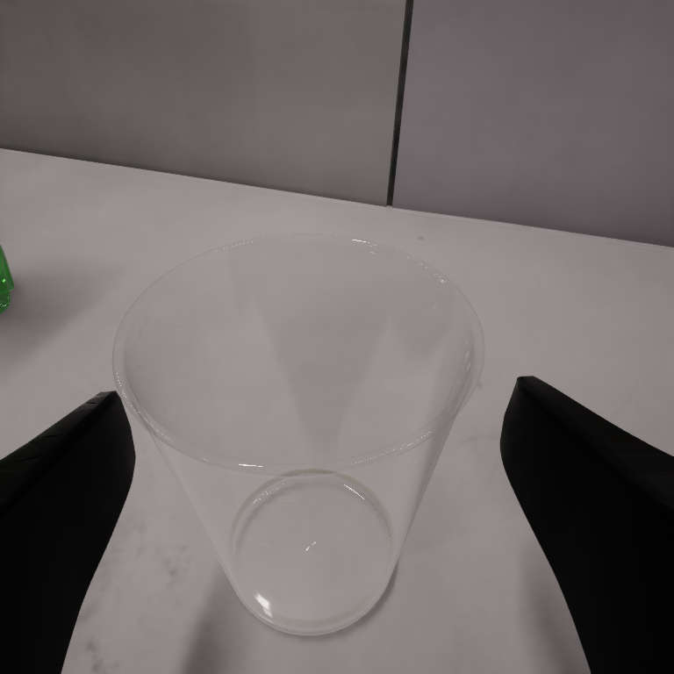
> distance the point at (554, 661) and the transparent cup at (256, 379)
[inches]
4.6 in
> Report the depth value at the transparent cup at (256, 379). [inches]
6.1 in
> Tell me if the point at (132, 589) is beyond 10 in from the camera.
no
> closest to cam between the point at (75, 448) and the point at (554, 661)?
the point at (75, 448)
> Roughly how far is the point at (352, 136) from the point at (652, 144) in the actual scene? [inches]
7.0 in
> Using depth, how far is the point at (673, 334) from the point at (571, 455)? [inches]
8.1 in
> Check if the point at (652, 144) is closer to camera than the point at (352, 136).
yes
